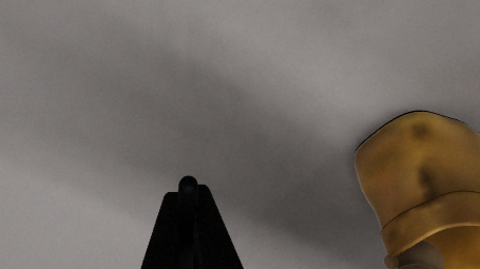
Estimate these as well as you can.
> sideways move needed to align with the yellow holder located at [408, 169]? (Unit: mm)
122 right
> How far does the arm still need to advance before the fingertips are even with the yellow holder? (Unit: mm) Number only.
89
